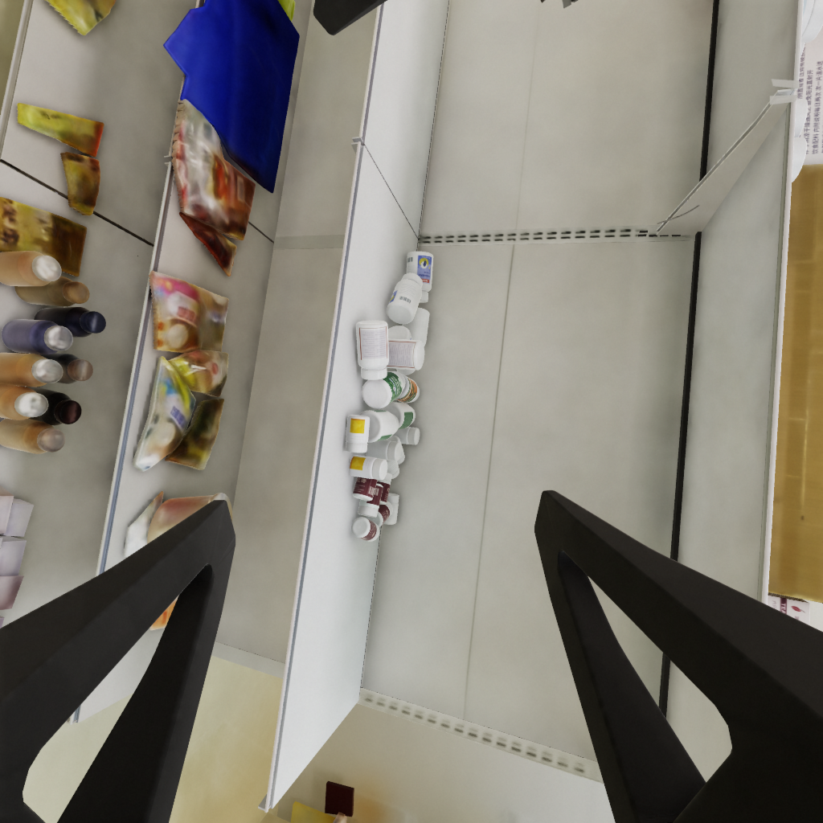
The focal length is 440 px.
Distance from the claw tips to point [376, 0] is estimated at 10.5 inches.
